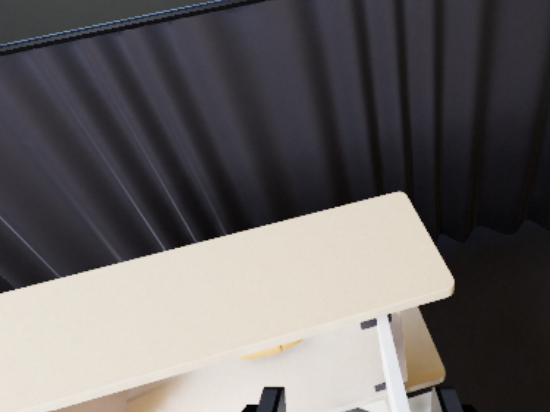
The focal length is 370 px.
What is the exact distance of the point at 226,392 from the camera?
15.92 inches

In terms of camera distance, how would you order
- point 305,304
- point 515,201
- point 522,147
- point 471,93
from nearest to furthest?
point 305,304
point 471,93
point 522,147
point 515,201

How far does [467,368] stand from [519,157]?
2.349 ft

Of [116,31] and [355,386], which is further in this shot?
[116,31]

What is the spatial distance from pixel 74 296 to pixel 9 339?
4.9 cm

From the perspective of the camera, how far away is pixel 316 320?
0.28m

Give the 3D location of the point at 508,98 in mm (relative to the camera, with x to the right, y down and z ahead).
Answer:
(745, -342, 1043)

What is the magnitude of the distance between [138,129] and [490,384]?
4.021 ft

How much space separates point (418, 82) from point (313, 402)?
0.95 m

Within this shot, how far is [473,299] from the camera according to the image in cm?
122.3

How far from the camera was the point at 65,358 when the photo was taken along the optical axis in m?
0.32

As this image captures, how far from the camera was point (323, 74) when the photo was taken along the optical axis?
40.09 inches

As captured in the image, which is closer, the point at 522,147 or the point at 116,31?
the point at 116,31

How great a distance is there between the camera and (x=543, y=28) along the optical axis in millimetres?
872

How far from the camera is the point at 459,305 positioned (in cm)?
122.4

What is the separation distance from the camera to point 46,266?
1388mm

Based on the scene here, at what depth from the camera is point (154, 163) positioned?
1131mm

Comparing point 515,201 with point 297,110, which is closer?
point 297,110

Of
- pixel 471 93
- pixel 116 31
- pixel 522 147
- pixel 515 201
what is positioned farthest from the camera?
pixel 515 201

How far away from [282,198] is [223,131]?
31.2cm

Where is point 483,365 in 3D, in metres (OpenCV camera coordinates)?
(0.641, 0.490, 1.062)

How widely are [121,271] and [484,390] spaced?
3.590 ft

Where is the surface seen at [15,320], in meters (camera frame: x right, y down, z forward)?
(-0.208, 0.093, 0.368)
